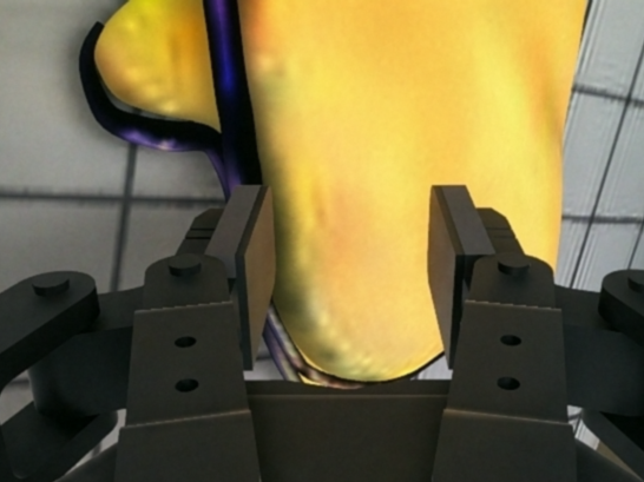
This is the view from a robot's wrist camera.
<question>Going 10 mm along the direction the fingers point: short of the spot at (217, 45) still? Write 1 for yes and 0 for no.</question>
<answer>1</answer>
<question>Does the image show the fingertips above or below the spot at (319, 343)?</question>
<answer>above</answer>
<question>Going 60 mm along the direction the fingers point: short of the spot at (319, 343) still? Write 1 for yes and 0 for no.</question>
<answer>0</answer>
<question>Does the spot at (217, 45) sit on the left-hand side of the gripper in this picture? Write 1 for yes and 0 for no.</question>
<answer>1</answer>
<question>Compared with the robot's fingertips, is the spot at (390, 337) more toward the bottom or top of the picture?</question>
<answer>bottom</answer>
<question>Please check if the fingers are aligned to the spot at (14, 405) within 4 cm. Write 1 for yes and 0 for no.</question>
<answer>0</answer>
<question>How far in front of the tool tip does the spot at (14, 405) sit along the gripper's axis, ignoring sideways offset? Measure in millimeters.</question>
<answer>15 mm</answer>
